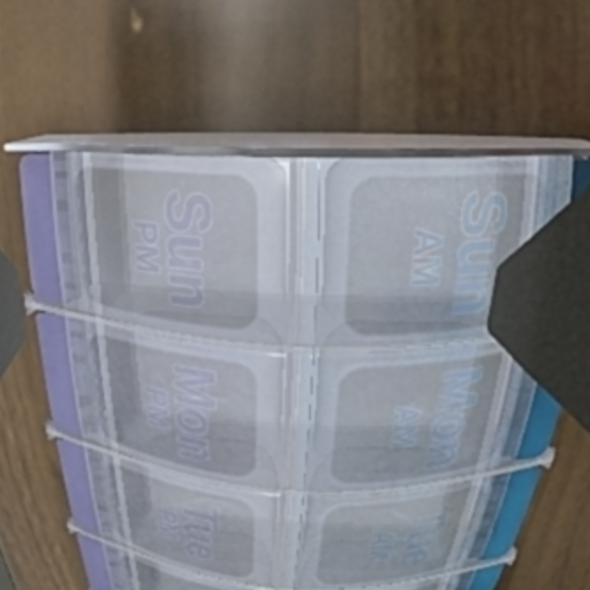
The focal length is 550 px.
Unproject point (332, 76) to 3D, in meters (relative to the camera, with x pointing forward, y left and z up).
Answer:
(0.098, -0.008, 0.041)

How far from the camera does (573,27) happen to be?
91 mm

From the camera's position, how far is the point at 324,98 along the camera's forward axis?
0.326 feet

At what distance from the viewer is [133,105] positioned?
10.2 cm

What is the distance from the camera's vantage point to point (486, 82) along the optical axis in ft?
0.316

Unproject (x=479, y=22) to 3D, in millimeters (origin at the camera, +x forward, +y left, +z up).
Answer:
(92, -37, 50)

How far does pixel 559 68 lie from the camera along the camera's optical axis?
0.094 m

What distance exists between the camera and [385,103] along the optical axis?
9.9 cm

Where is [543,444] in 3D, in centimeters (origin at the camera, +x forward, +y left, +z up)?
(10.7, -5.3, -3.3)

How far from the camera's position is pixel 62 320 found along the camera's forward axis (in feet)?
0.335

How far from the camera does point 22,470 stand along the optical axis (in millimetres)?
142

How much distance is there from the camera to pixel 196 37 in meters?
0.096
